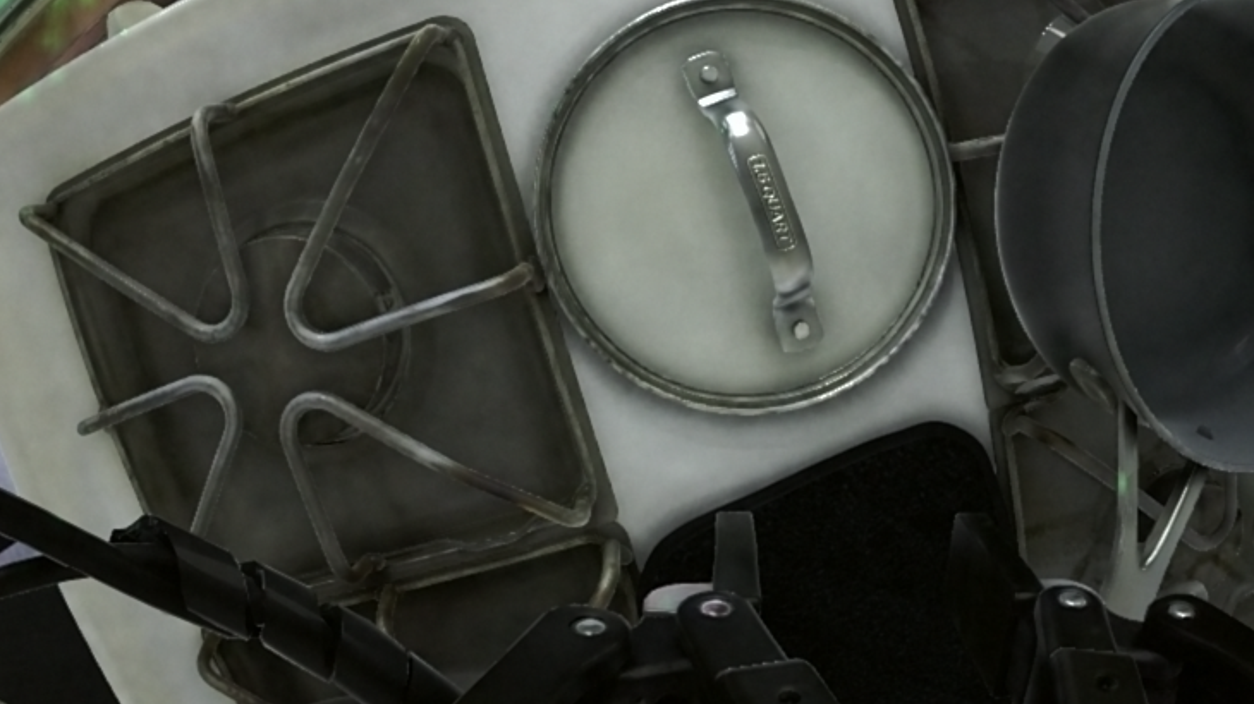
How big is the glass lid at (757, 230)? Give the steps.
Physical size ≈ 16.9 cm
Opposite edges: (648, 12), (839, 393)
Apparent size = √((839 - 648)² + (393 - 12)²) = 426 px
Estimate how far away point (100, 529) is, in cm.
33.3
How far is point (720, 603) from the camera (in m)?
0.119
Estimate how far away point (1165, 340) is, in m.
0.301
